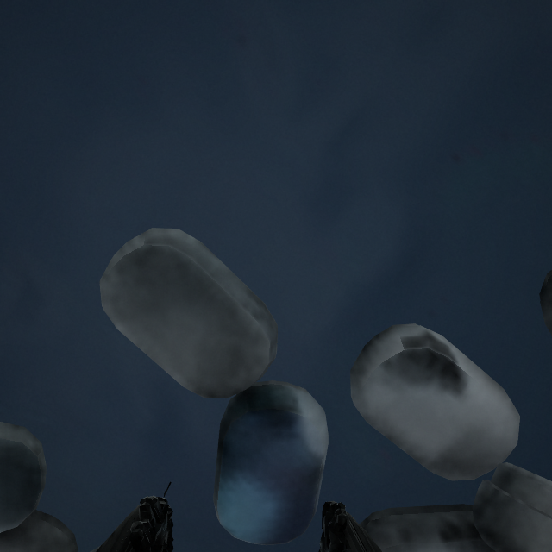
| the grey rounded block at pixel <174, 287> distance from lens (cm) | 8.9 |
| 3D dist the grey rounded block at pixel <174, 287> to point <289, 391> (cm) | 3.0 |
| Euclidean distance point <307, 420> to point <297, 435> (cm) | 0.3 |
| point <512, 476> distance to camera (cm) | 8.2 |
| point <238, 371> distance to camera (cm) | 9.4 |
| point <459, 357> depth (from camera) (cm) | 9.6 |
